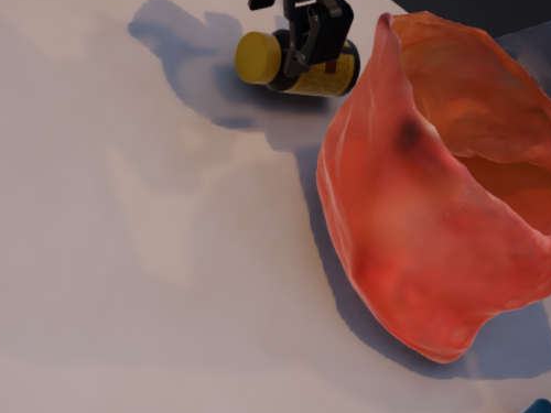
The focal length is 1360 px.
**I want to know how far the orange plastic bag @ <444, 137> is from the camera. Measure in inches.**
It's roughly 43.4 inches from the lens.

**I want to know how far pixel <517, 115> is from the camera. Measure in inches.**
It's roughly 42.2 inches from the lens.

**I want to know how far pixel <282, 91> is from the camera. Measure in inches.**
It's roughly 44.1 inches from the lens.

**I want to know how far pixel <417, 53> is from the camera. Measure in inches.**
It's roughly 43.2 inches from the lens.

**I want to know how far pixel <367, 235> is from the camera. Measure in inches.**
It's roughly 37.9 inches from the lens.

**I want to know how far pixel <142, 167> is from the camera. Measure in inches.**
It's roughly 38.7 inches from the lens.

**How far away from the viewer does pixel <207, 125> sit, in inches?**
41.6 inches or so.

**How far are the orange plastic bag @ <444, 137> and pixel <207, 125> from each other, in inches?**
Straight line: 7.7 inches.

